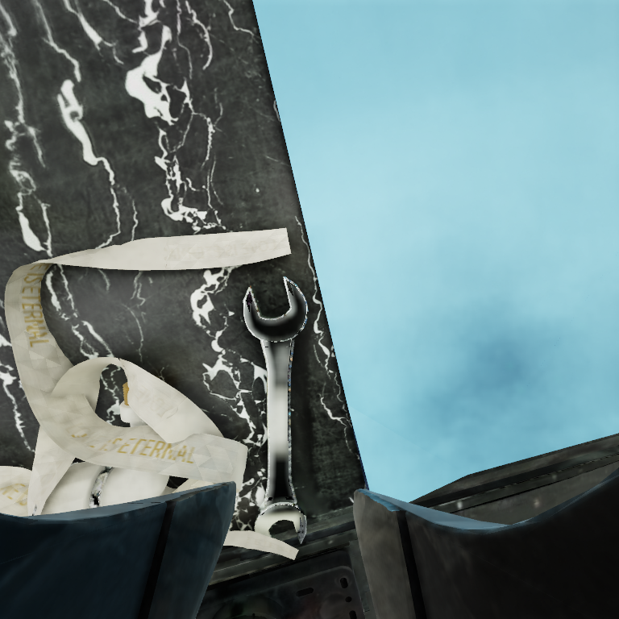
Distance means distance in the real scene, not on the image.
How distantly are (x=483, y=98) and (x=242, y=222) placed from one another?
0.19 metres

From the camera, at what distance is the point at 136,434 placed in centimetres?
13.3

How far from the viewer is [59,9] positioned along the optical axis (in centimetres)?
13.0

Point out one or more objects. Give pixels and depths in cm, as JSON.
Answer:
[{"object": "cream ribbon", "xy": [71, 418], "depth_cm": 13.4}, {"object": "silver wrench", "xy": [277, 352], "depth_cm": 15.4}]

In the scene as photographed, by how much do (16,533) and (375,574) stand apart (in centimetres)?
8.4

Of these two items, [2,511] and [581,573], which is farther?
[2,511]

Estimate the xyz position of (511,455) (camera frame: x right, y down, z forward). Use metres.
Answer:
(0.176, 0.127, 0.175)

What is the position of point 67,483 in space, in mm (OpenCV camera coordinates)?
(-157, 113, 130)

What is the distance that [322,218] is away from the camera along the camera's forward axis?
14.6 centimetres

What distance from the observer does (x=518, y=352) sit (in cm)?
16.5

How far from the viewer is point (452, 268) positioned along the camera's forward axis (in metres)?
0.15

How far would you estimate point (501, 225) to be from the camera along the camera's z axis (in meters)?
0.15

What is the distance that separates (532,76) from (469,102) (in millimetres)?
49

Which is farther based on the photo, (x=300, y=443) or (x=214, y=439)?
(x=300, y=443)

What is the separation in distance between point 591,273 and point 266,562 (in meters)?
0.38

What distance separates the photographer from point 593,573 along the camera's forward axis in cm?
1.7

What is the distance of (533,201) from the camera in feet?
0.50
